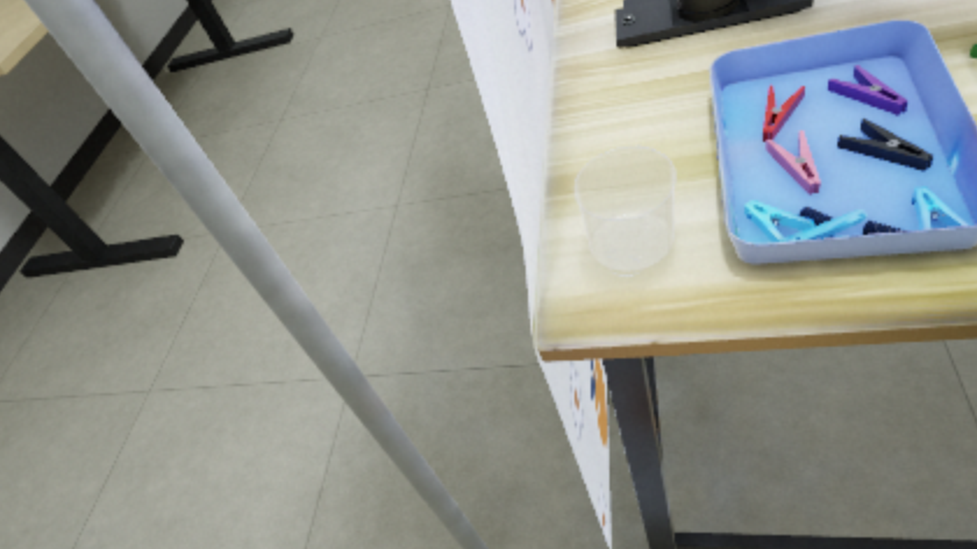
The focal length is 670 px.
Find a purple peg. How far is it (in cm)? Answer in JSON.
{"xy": [871, 94], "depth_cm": 60.2}
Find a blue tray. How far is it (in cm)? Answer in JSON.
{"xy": [754, 73], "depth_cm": 67.7}
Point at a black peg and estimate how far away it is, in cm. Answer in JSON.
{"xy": [882, 140], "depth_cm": 56.9}
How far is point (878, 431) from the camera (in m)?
1.149
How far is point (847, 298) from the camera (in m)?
0.495
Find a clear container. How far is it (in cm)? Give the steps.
Position in the image: (626, 205)
Endpoints: (625, 147), (625, 272)
Apparent size = 272 - 147 = 125 px
Actual size ~ 10.6 cm
Distance from the camera = focal length * actual size / apparent size = 670 * 10.6 / 125 = 56.8 cm
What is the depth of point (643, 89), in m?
0.734
